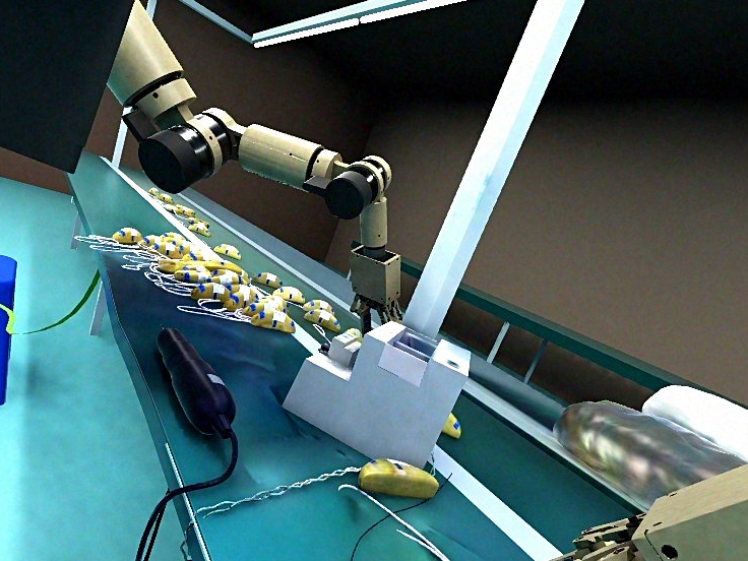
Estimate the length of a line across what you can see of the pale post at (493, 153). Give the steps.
True size ≈ 5.5 cm
Edge pixels: (476, 146), (513, 162)
Size in the image = √((513 − 476)² + (162 − 146)²) = 40 px
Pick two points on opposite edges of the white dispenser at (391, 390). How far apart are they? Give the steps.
True size ≈ 18.8 cm
Edge pixels: (316, 354), (448, 418)
Size in the image = √((448 − 316)² + (418 − 354)²) = 147 px
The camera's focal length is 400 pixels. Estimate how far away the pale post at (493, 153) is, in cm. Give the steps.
Distance = focal length × true size / size in the image = 400 × 5.5 / 40 = 55.0 cm
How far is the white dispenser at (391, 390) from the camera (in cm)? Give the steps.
Distance = focal length × true size / size in the image = 400 × 18.8 / 147 = 51.2 cm
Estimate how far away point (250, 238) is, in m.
1.898
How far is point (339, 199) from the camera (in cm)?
53.6
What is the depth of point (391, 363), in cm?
47.0
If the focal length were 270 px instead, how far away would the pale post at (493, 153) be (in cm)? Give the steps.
Distance = focal length × true size / size in the image = 270 × 5.5 / 40 = 37.1 cm
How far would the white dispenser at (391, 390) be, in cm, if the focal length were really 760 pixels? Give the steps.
Distance = focal length × true size / size in the image = 760 × 18.8 / 147 = 97.2 cm
